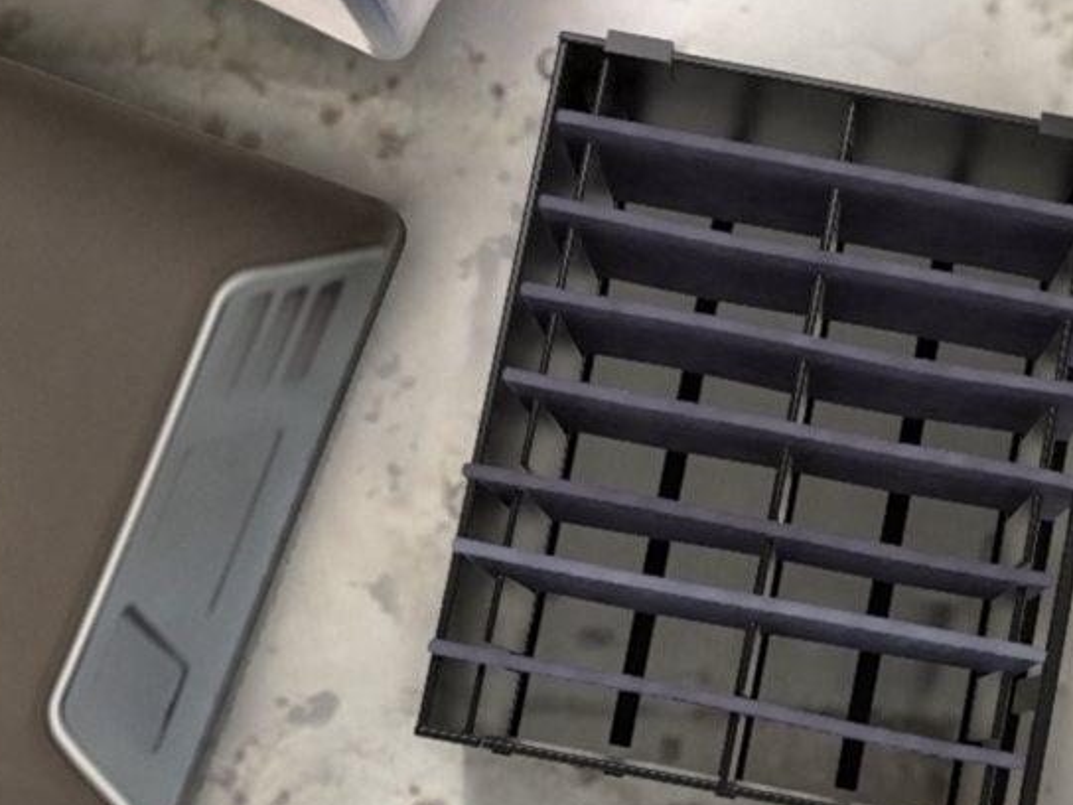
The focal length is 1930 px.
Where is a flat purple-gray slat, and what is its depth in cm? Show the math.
Position in the image: (667, 527)
Endpoints: (485, 486), (1045, 590)
Span in the image = √((1045 - 485)² + (590 - 486)²) = 570 px
Real span ≈ 10.4 cm
Depth = focal length · real span / span in the image = 1930 · 10.4 / 570 = 35.2 cm
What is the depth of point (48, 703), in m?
0.380
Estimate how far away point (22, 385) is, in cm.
38.8
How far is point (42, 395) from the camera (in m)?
0.388
